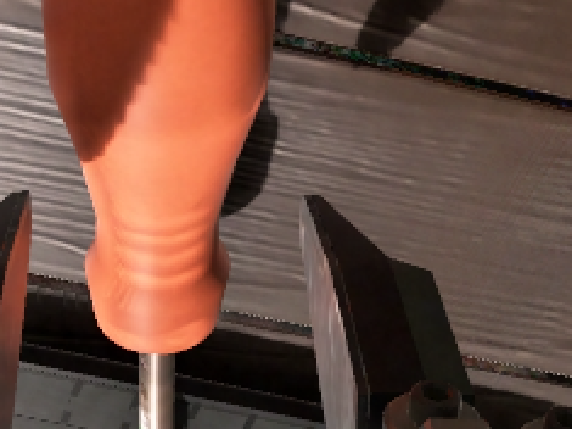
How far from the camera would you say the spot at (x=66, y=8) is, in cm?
roughly 17.7 centimeters
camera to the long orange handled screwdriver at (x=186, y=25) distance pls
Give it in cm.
roughly 17.4 centimeters
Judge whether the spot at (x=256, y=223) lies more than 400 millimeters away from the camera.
no
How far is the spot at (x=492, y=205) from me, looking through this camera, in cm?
roughly 23.8 centimeters
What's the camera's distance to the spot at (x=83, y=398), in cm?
roughly 25.0 centimeters
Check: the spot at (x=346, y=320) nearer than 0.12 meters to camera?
no
